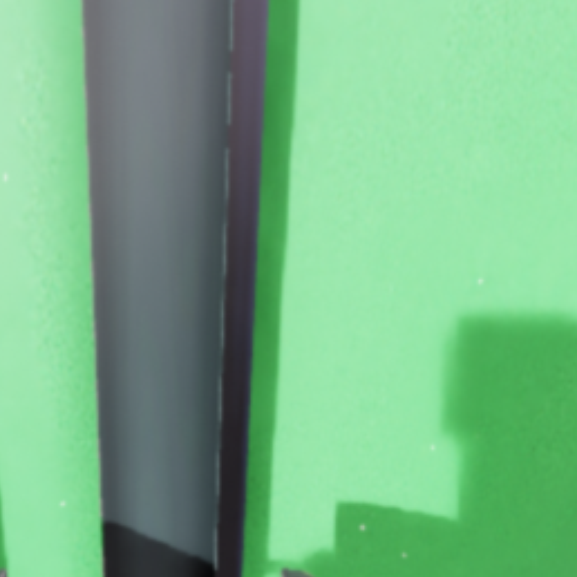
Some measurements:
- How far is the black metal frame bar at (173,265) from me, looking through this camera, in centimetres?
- 14.8 centimetres
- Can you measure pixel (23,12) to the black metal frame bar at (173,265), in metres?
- 0.074 metres
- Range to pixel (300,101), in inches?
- 6.8 inches
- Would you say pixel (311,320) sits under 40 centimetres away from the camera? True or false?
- true
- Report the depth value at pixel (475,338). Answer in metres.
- 0.206 metres
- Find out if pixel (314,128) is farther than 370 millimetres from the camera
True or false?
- false
